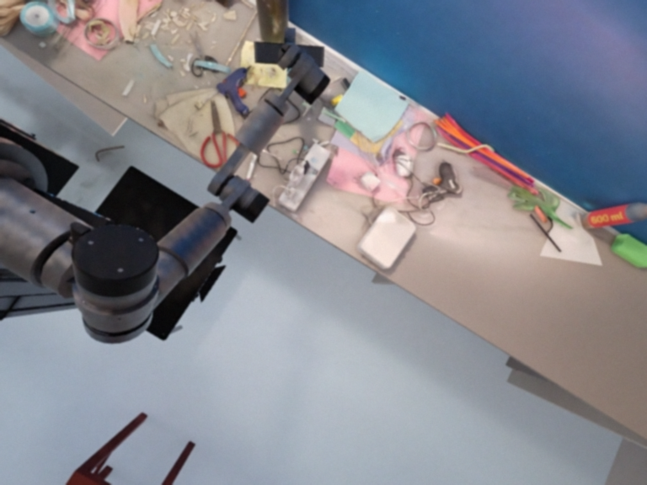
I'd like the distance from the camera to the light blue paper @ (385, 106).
0.92 m

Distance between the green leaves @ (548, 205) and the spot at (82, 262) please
1.12 m

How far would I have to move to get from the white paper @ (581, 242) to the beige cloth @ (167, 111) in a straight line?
1.28 m

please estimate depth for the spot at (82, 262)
0.29 m

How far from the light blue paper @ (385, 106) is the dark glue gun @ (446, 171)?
0.26 m

